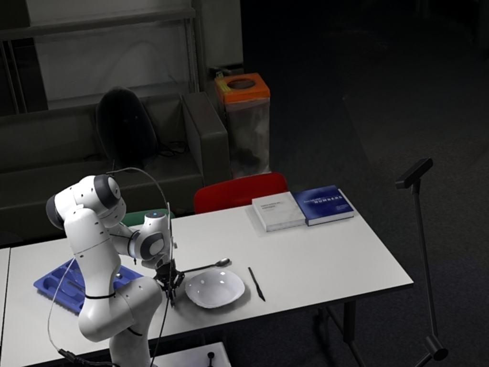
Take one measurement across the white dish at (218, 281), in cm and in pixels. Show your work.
Physical size ≈ 21.1 cm
Opposite edges: (188, 297), (241, 279)
Size in the image = √((241 − 188)² + (297 − 279)²) = 56 px
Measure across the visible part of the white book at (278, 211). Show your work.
Physical size ≈ 18.8 cm
Opposite edges: (257, 216), (299, 207)
Size in the image = √((299 − 257)² + (216 − 207)²) = 43 px
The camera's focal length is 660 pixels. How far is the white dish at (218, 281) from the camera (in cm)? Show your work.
Depth = focal length × physical size / size in the image = 660 × 21.1 / 56 = 248.7 cm
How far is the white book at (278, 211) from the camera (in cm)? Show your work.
Depth = focal length × physical size / size in the image = 660 × 18.8 / 43 = 288.6 cm
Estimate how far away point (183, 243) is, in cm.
277.3
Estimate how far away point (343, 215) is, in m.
2.87
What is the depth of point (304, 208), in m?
2.90
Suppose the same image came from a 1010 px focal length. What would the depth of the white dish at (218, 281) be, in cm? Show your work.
Depth = focal length × physical size / size in the image = 1010 × 21.1 / 56 = 380.6 cm
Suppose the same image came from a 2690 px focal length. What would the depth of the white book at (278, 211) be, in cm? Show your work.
Depth = focal length × physical size / size in the image = 2690 × 18.8 / 43 = 1176.1 cm
